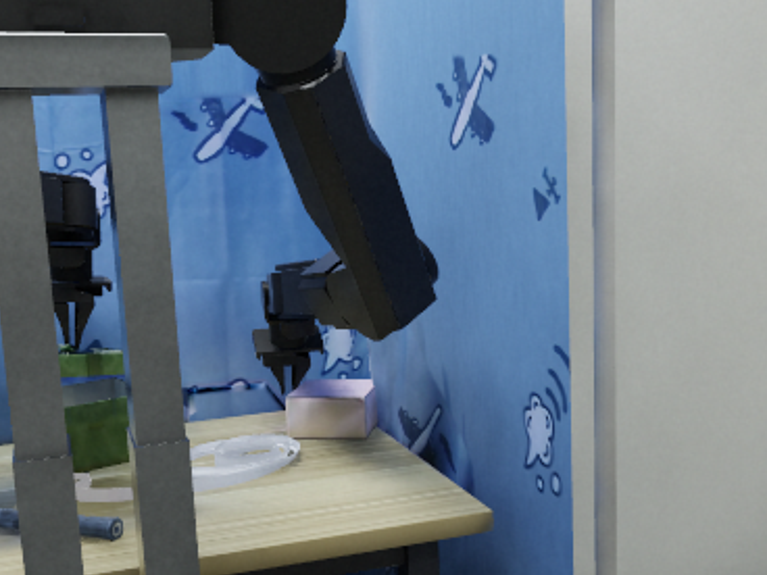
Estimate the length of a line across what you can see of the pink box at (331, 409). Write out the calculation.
Actual size ≈ 14.0 cm
Edges: (286, 409), (377, 409)
Size in pixels = 377 − 286 = 91 px
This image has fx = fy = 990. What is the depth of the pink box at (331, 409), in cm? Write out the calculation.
Distance = focal length × actual size ÷ size in pixels = 990 × 14.0 ÷ 91 = 152.3 cm
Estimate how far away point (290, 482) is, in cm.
128.3
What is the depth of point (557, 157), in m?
0.978
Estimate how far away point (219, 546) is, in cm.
106.9
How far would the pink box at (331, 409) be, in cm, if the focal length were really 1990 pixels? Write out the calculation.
Distance = focal length × actual size ÷ size in pixels = 1990 × 14.0 ÷ 91 = 306.2 cm
